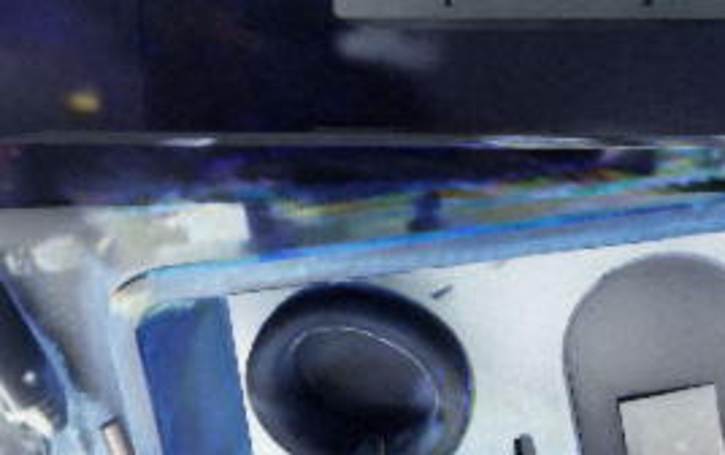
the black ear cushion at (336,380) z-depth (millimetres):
267
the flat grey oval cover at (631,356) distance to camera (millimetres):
233
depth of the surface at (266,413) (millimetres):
253
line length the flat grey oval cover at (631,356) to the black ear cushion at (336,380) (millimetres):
138
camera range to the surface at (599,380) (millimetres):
241
